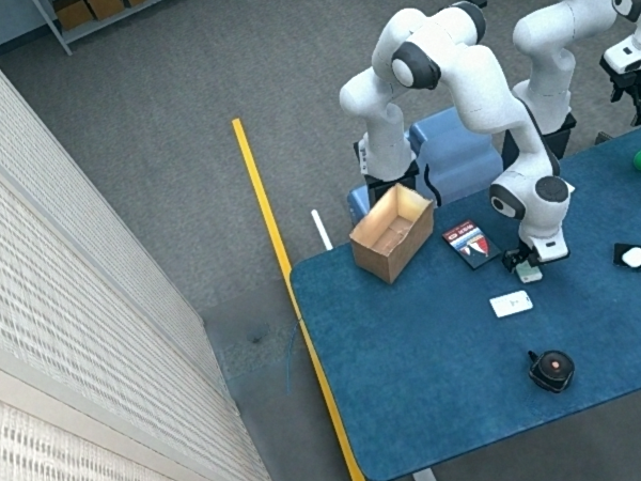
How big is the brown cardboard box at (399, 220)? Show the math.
Actual span ≈ 26.7 cm
Edge pixels: (363, 268), (420, 195)
Span in pixels = √((420 − 363)² + (268 − 195)²) = 93 px
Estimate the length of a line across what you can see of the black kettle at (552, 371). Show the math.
Actual span ≈ 10.4 cm
Edge pixels: (529, 371), (574, 371)
Span in pixels = 574 − 529 = 45 px
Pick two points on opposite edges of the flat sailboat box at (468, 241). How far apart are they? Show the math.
Actual span ≈ 14.8 cm
Edge pixels: (454, 227), (488, 261)
Span in pixels = √((488 − 454)² + (261 − 227)²) = 48 px
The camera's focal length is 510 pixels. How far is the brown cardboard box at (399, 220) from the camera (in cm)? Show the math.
Depth = focal length × actual span ÷ span in pixels = 510 × 26.7 ÷ 93 = 146.4 cm
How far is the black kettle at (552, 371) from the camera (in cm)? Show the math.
Depth = focal length × actual span ÷ span in pixels = 510 × 10.4 ÷ 45 = 117.9 cm
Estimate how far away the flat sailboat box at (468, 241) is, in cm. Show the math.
Depth = focal length × actual span ÷ span in pixels = 510 × 14.8 ÷ 48 = 157.2 cm
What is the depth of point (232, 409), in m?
2.102
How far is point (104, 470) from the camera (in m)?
0.739
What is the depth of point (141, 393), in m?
1.051
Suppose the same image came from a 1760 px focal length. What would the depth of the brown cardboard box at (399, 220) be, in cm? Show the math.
Depth = focal length × actual span ÷ span in pixels = 1760 × 26.7 ÷ 93 = 505.3 cm
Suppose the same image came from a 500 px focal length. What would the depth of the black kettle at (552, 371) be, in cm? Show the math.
Depth = focal length × actual span ÷ span in pixels = 500 × 10.4 ÷ 45 = 115.6 cm
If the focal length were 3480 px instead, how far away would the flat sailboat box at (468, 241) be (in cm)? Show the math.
Depth = focal length × actual span ÷ span in pixels = 3480 × 14.8 ÷ 48 = 1073.0 cm
